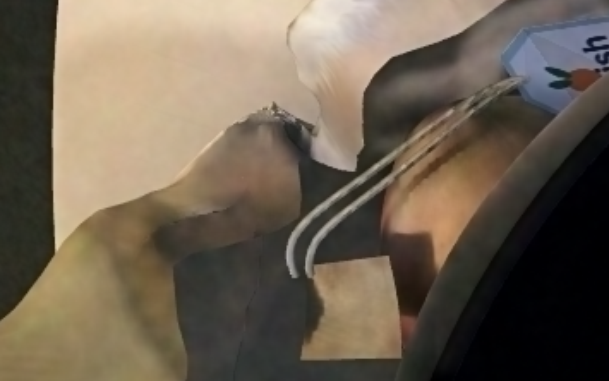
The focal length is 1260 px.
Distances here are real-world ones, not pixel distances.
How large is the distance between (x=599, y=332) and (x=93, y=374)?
0.276 feet

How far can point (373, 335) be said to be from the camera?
22.0cm

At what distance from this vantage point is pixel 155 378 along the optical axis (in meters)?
0.203

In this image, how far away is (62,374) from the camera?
201 mm

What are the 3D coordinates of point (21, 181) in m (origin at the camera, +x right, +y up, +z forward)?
(-0.303, 0.010, 1.351)

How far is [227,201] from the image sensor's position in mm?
231

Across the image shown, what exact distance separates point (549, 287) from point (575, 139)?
0.070m

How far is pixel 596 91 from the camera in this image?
15.1 cm

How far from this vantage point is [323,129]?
0.793 ft

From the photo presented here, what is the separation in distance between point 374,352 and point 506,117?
53 millimetres

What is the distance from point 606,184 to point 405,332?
57mm

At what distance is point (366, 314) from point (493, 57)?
67mm

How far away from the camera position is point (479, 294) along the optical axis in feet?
0.449

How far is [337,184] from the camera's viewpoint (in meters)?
0.267

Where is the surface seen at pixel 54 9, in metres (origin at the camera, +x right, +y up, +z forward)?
(-0.246, 0.177, 1.245)

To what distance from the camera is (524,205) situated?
139 millimetres

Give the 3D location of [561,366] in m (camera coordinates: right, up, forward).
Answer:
(0.043, -0.030, 0.210)

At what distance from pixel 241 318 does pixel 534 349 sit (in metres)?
0.083
